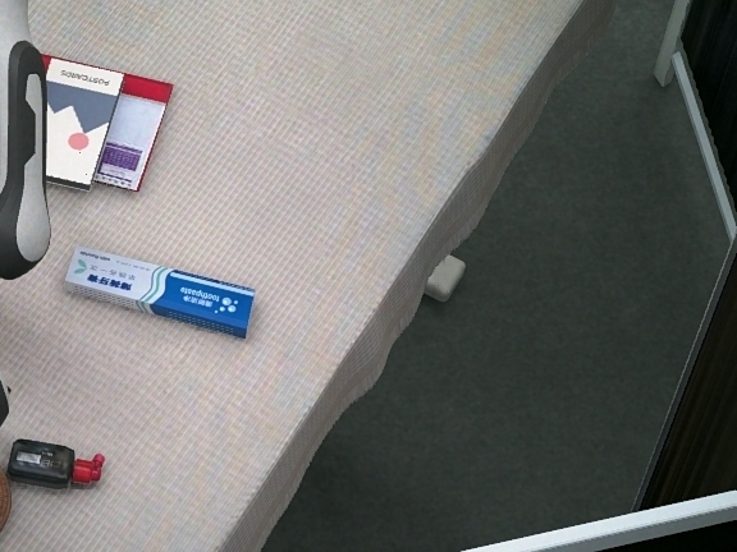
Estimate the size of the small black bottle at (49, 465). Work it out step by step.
True size: about 7.7 cm
Edges: (8, 459), (73, 469)
Size in the image = sqrt((73 - 8)^2 + (469 - 459)^2) = 66 px
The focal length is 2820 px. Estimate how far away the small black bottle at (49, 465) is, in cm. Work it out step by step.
Depth = focal length * true size / size in the image = 2820 * 7.7 / 66 = 329.0 cm
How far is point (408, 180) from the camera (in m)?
3.53
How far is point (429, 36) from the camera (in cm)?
364.6
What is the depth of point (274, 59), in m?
3.62
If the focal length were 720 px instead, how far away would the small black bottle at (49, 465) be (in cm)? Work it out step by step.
Depth = focal length * true size / size in the image = 720 * 7.7 / 66 = 84.0 cm
